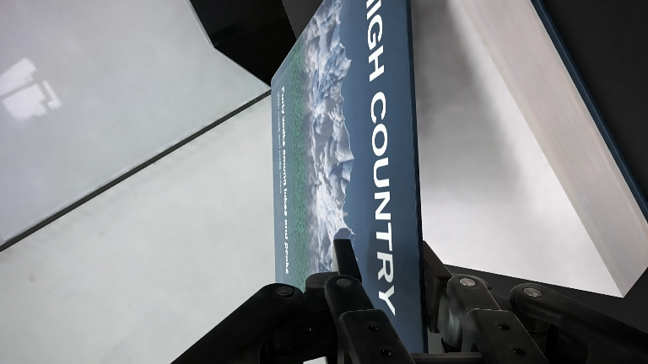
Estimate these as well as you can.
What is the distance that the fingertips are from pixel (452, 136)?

I estimate 8.8 cm.

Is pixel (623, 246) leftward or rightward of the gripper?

I'd say right.

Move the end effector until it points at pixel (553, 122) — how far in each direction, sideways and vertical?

That's 8.1 cm to the right and 5.9 cm up.

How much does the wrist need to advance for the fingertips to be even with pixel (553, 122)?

Close to 1.6 cm.

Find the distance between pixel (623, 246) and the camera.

The depth is 18.4 cm.

